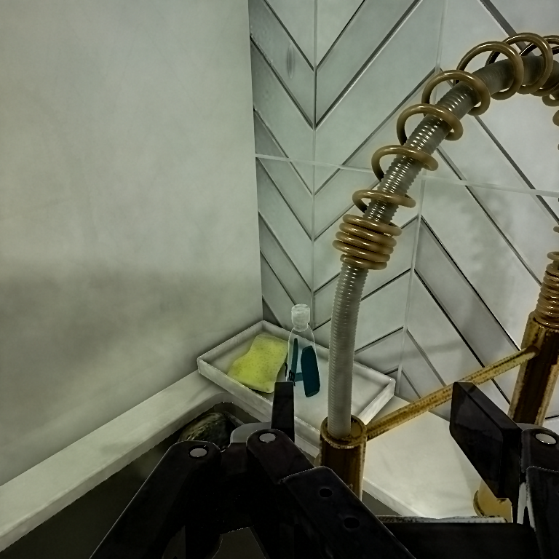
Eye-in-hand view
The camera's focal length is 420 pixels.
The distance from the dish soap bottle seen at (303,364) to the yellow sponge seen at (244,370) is 0.091 m.
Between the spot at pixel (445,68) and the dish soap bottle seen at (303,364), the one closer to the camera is the spot at pixel (445,68).
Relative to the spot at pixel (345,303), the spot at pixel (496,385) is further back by 0.279 m.
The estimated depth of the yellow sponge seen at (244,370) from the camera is 0.591 m.
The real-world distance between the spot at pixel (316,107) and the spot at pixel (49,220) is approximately 0.329 m.
